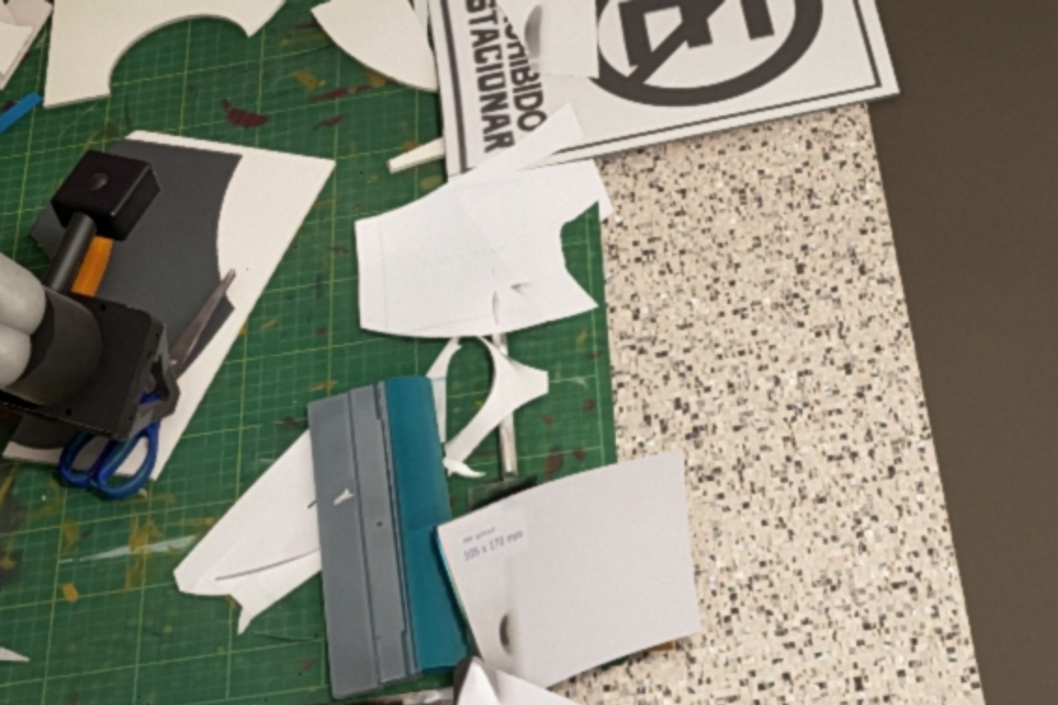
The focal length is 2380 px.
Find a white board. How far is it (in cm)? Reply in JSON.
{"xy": [209, 206], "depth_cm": 142.0}
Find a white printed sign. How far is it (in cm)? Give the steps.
Pixel: (491, 103)
Edges: (438, 91), (884, 37)
Size in the image = sqrt((884 - 438)^2 + (91 - 37)^2) = 449 px
True size: about 26.7 cm
Depth = focal length * true size / size in the image = 2380 * 26.7 / 449 = 141.5 cm
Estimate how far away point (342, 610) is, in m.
1.22
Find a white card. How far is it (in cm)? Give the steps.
Pixel: (575, 577)
Edges: (463, 614), (688, 534)
Size in the image = sqrt((688 - 463)^2 + (614 - 534)^2) = 239 px
True size: about 11.9 cm
Depth = focal length * true size / size in the image = 2380 * 11.9 / 239 = 118.5 cm
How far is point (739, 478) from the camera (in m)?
1.23
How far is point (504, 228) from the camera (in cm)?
136.2
